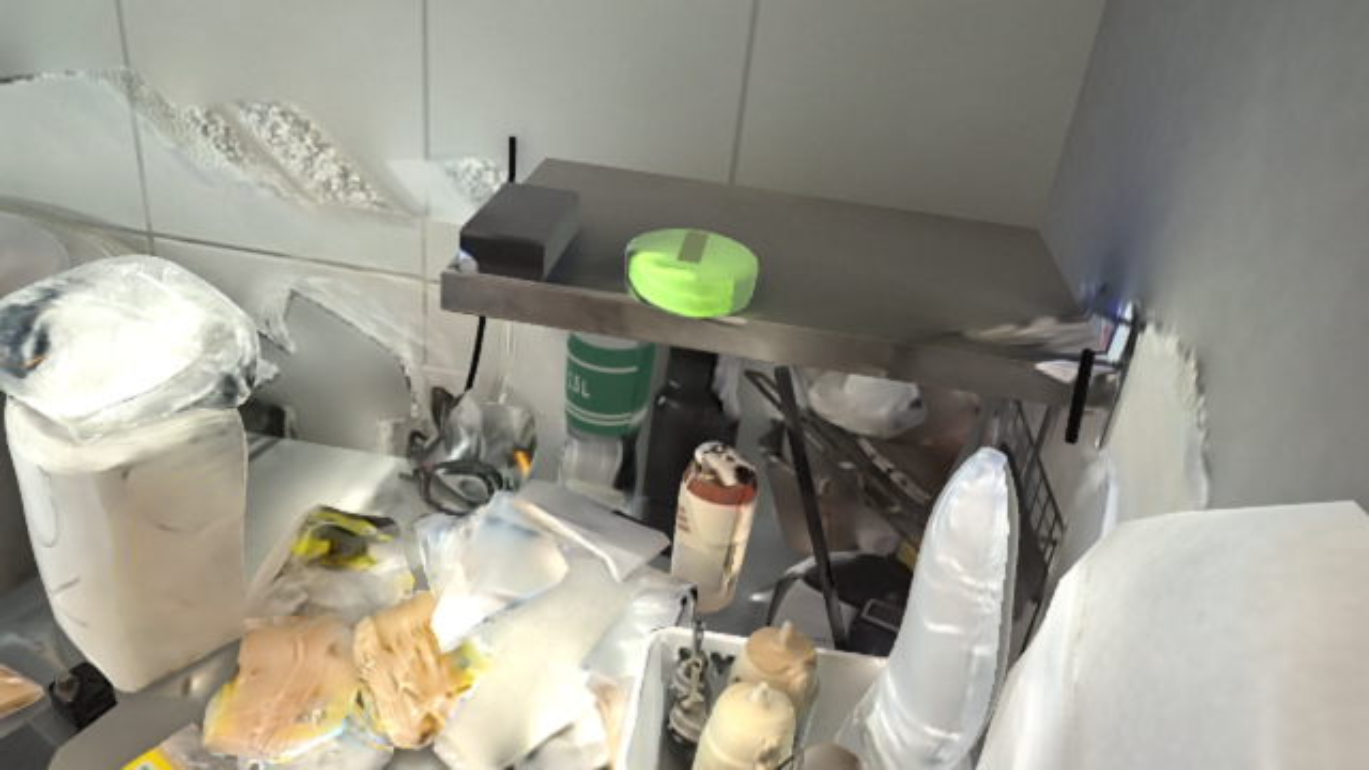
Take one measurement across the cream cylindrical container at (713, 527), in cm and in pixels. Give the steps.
Physical size ≈ 6.9 cm
Opposite edges: (676, 521), (748, 533)
Apparent size = √((748 − 676)² + (533 − 521)²) = 73 px
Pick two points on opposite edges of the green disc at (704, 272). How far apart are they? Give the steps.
Physical size ≈ 9.2 cm
Opposite edges: (624, 272), (756, 272)
Apparent size = 756 − 624 = 132 px
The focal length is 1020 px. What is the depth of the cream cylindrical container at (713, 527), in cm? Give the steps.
Depth = focal length × physical size ÷ apparent size = 1020 × 6.9 ÷ 73 = 96.4 cm
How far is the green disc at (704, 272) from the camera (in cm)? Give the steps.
Depth = focal length × physical size ÷ apparent size = 1020 × 9.2 ÷ 132 = 71.1 cm
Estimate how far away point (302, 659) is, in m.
0.870
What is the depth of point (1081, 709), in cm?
46.0
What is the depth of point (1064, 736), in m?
0.470
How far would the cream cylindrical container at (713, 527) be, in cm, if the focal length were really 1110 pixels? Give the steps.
Depth = focal length × physical size ÷ apparent size = 1110 × 6.9 ÷ 73 = 104.9 cm
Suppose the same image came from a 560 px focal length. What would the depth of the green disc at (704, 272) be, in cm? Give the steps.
Depth = focal length × physical size ÷ apparent size = 560 × 9.2 ÷ 132 = 39.0 cm
